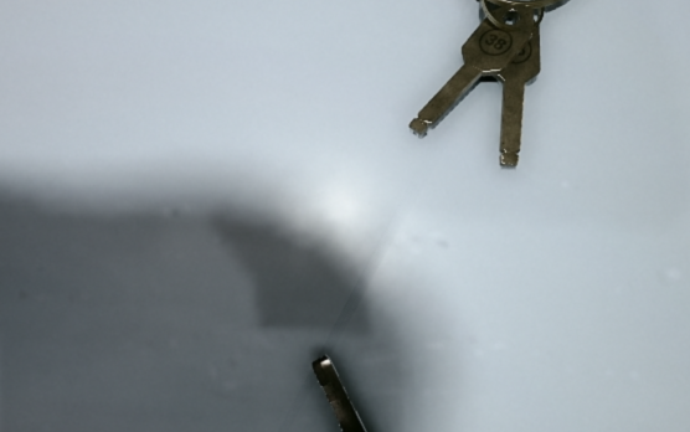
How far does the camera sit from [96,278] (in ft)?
0.420

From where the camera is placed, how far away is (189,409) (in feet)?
0.396

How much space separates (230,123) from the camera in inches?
5.27

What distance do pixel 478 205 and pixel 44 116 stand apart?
0.131 metres

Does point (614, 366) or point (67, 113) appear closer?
point (614, 366)

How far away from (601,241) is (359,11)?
3.72 inches

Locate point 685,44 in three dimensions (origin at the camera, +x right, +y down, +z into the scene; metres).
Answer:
(0.096, -0.049, 0.130)

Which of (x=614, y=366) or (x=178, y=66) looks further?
(x=178, y=66)

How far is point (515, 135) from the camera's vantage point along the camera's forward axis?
0.125 metres

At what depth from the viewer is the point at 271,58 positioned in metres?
0.137

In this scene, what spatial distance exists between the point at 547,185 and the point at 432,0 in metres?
0.065

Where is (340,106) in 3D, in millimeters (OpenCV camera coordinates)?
(-1, -32, 133)

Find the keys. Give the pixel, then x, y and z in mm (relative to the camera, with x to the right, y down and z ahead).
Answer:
(497, 37), at (43, -50, 129)

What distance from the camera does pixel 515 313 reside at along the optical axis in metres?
0.120

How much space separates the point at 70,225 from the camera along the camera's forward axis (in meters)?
0.131

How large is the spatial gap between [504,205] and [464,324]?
34 mm

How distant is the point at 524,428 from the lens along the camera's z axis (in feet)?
0.376
